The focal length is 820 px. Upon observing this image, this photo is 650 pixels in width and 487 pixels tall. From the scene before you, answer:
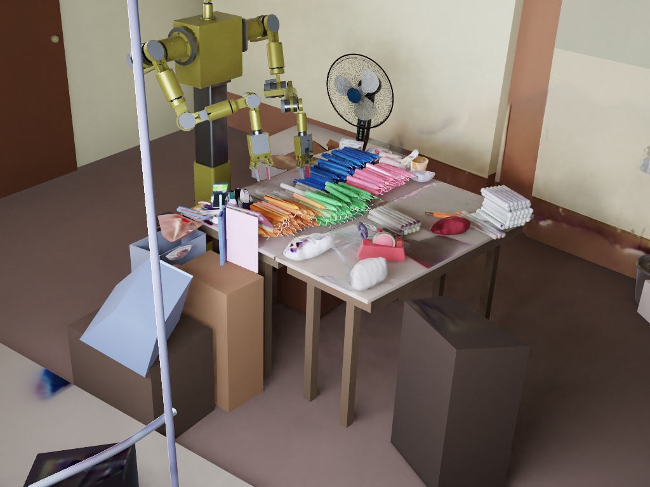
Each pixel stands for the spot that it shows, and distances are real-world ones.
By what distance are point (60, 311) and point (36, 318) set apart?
0.13 metres

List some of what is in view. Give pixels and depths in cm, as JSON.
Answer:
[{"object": "pale pink rectangular panel", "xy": [245, 244], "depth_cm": 357.5}, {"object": "packed white candles", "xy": [383, 216], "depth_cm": 377.4}, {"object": "electric fan", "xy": [365, 96], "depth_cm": 500.7}]

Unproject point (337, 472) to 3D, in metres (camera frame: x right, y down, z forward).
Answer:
(0.051, 0.945, 3.403)

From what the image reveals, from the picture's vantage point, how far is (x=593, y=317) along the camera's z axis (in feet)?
14.93

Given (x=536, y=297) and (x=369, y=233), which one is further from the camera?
(x=536, y=297)

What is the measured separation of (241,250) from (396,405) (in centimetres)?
94.0

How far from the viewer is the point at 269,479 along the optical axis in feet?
11.00

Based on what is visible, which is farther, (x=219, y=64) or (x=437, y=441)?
(x=219, y=64)

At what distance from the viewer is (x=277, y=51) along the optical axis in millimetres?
4157

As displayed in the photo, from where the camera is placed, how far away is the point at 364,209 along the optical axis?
3858mm

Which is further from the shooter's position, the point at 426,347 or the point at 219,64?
the point at 219,64

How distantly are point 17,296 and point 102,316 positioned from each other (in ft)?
4.88

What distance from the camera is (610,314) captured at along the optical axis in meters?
4.58

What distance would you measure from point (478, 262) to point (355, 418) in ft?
5.64

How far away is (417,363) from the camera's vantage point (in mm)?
3235

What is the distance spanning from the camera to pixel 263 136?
3667 mm

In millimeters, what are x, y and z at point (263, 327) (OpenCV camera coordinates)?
(-283, 388, 3807)

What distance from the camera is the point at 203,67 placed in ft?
12.58
